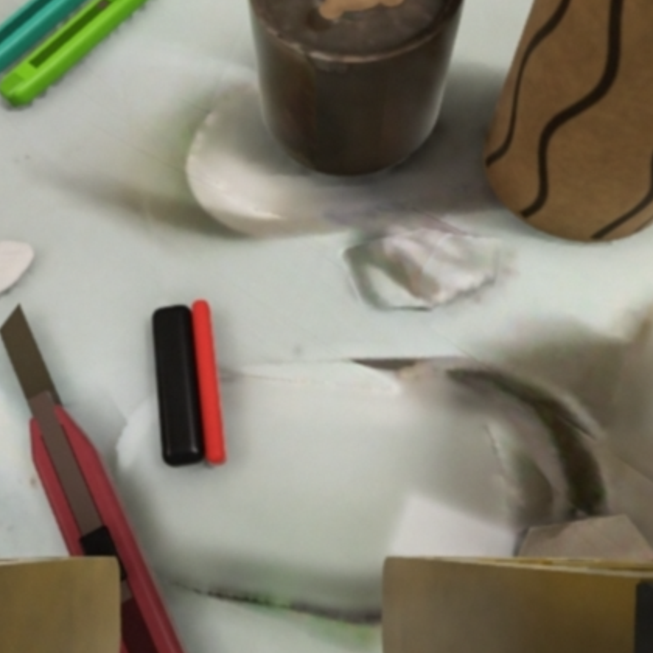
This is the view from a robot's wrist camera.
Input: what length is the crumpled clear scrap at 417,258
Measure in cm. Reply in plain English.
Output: Roughly 5.0cm at its longest.
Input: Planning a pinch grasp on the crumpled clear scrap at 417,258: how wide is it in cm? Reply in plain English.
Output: Somewhere near 2.8cm.
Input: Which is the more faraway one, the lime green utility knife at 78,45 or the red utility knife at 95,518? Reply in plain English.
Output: The lime green utility knife is the more distant one.
